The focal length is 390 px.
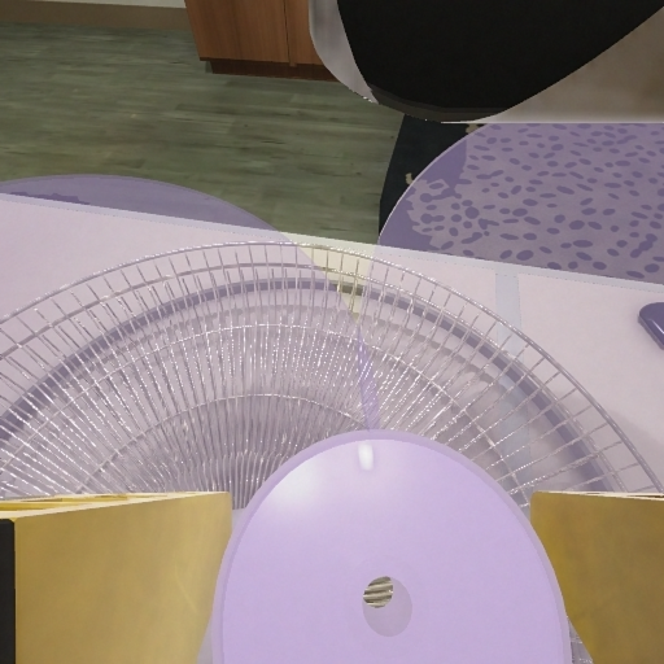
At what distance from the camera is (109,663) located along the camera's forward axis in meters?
0.043

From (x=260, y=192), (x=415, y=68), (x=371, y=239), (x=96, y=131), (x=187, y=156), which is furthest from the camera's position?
(x=96, y=131)

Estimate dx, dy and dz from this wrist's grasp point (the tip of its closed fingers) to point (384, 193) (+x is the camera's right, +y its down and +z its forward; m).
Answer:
(0.153, -0.473, 1.116)

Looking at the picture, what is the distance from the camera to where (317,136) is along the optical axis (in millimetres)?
1424

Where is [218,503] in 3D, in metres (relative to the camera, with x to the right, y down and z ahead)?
(-0.023, 0.035, 0.079)

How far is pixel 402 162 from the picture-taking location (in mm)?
1287

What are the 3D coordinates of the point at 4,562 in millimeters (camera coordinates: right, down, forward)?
(-25, 18, 30)

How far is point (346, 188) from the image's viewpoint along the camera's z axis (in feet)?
4.148

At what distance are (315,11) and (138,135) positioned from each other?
68.94 inches

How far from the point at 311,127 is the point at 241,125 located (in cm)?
26.8

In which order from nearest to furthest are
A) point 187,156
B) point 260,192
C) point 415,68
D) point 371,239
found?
1. point 415,68
2. point 371,239
3. point 260,192
4. point 187,156

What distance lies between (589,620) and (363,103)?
1770 millimetres

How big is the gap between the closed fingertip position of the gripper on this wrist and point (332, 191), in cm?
127.3

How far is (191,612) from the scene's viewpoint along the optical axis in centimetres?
6.6

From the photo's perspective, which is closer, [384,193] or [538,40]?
[538,40]

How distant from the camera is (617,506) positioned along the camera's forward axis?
6.2cm

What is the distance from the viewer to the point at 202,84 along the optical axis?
1.637 m

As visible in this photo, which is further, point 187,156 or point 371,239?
point 187,156

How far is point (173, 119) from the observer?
58.81 inches

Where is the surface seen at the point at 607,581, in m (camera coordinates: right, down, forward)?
(0.046, 0.041, 0.064)

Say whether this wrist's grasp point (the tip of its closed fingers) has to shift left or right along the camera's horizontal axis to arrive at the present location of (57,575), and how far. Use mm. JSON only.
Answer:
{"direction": "left", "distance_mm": 36}

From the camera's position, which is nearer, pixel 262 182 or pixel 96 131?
pixel 262 182

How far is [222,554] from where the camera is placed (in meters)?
0.082

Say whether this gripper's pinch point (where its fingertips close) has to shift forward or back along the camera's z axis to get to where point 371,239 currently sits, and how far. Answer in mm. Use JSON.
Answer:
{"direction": "forward", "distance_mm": 1052}

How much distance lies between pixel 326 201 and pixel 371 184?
0.170 metres

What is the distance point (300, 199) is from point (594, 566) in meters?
1.270

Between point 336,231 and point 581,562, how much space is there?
114.1 cm
